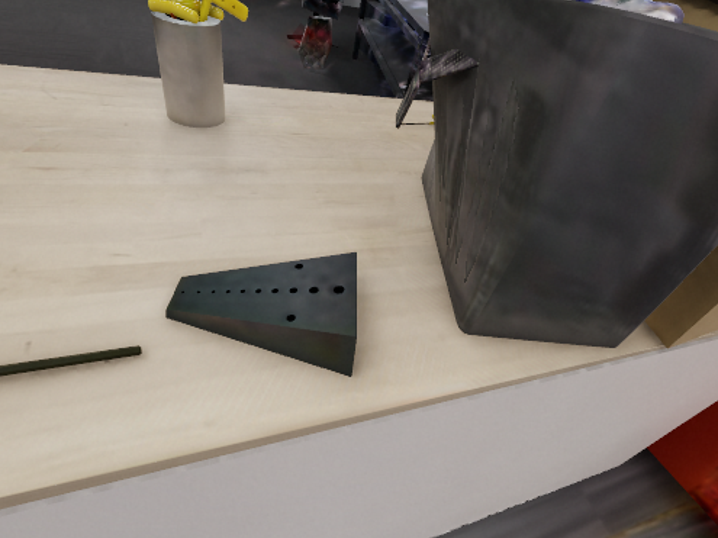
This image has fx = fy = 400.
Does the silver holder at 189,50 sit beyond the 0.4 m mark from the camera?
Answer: yes
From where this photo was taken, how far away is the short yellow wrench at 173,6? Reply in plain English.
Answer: The z-distance from the camera to the short yellow wrench at 173,6 is 0.621 m.
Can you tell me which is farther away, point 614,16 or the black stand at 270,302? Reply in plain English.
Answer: Of point 614,16 and the black stand at 270,302, the one farther from the camera is the black stand at 270,302.
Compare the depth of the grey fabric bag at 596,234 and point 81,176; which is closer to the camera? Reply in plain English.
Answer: Checking the grey fabric bag at 596,234 against point 81,176, the one with less depth is the grey fabric bag at 596,234.
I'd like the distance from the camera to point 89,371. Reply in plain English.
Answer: Point 89,371 appears at a camera distance of 0.349 m.
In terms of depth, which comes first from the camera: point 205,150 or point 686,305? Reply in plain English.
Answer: Comparing point 205,150 with point 686,305, the nearer to the camera is point 686,305.
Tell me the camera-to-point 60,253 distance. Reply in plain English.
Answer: In camera coordinates, point 60,253 has a depth of 0.447 m.
